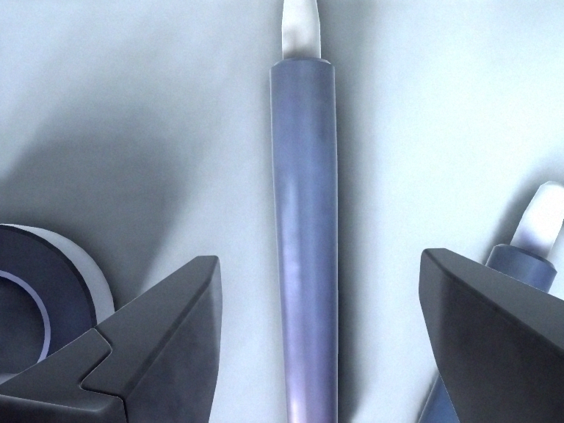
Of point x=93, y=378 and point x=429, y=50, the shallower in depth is point x=93, y=378.
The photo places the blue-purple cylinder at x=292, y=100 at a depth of 14.4 centimeters.
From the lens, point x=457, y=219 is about 16.3 centimeters away.
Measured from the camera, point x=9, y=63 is 15.4 centimeters away.
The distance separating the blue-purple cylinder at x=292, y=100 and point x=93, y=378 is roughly 9.7 centimeters.
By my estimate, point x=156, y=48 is 15.8 centimeters from the camera.
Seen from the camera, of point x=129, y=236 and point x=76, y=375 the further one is point x=129, y=236.
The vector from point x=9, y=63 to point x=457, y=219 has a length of 12.7 centimeters.
